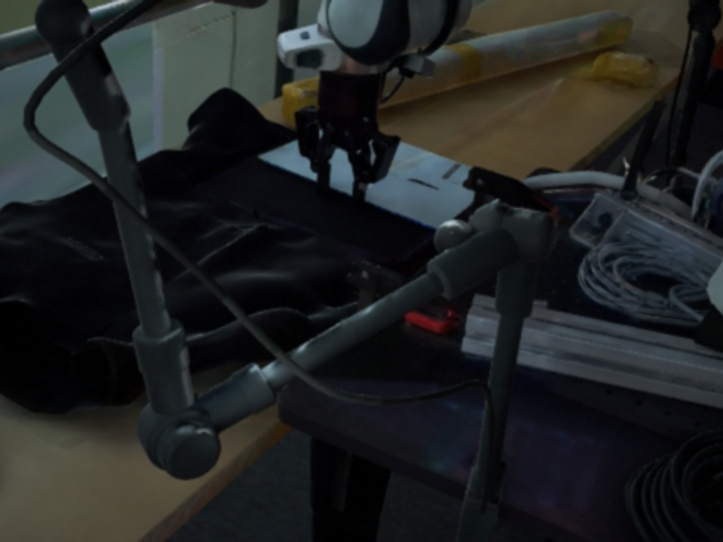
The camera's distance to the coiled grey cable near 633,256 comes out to 1.10 metres.
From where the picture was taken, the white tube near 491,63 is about 1.86 metres away.
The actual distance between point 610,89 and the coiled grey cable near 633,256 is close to 0.89 metres.
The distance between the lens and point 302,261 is 1.24 metres.
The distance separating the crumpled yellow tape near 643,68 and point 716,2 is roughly 0.81 metres.
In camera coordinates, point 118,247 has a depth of 1.23 metres.
